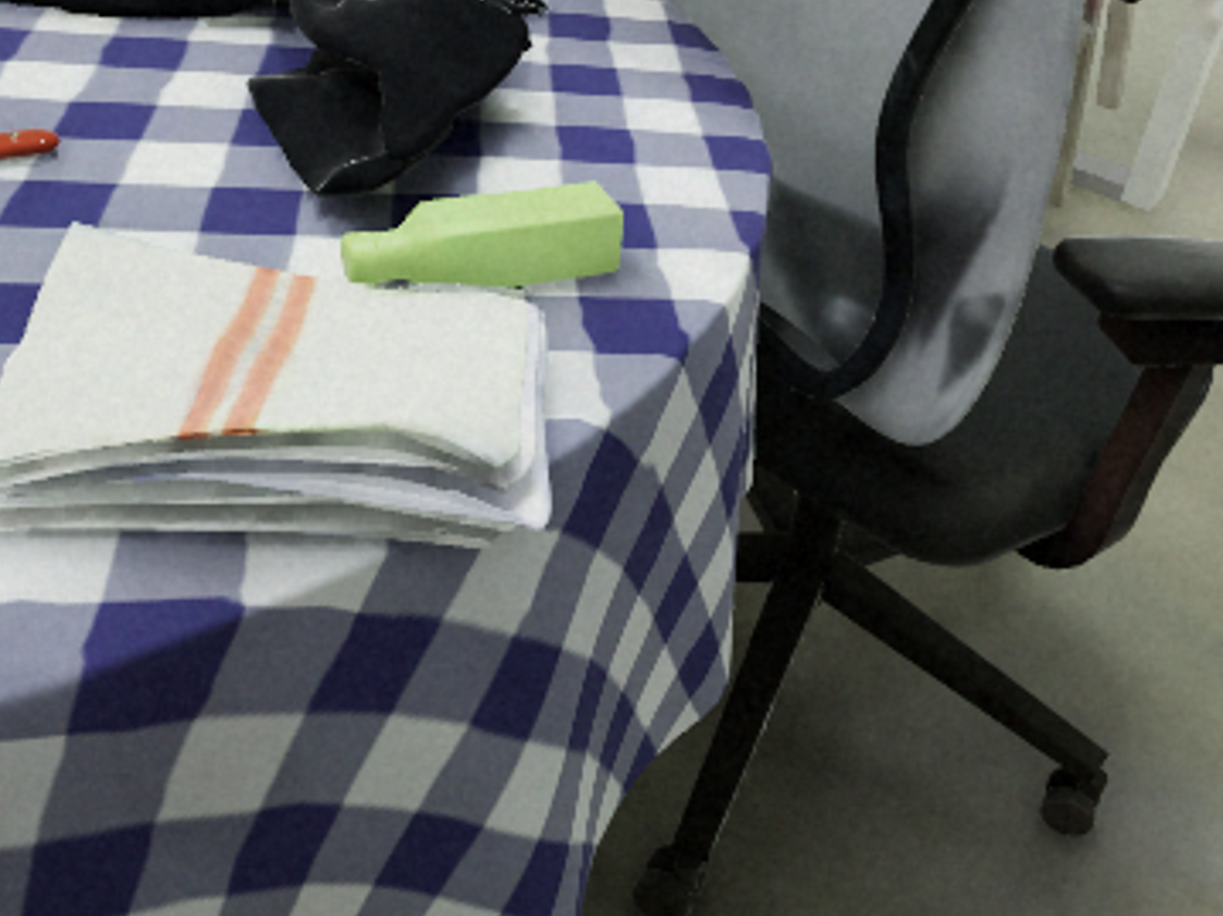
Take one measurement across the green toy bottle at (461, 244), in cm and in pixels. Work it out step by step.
Physical size ≈ 12.1 cm
Edges: (340, 259), (622, 226)
Size in pixels = √((622 − 340)² + (259 − 226)²) = 284 px
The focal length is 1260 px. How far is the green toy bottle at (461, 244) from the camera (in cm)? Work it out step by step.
Distance from the camera = focal length × physical size ÷ size in pixels = 1260 × 12.1 ÷ 284 = 53.7 cm
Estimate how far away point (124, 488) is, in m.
0.399
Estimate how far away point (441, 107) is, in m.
0.597
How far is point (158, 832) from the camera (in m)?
0.407
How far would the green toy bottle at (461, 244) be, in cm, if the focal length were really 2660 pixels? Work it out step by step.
Distance from the camera = focal length × physical size ÷ size in pixels = 2660 × 12.1 ÷ 284 = 113.3 cm
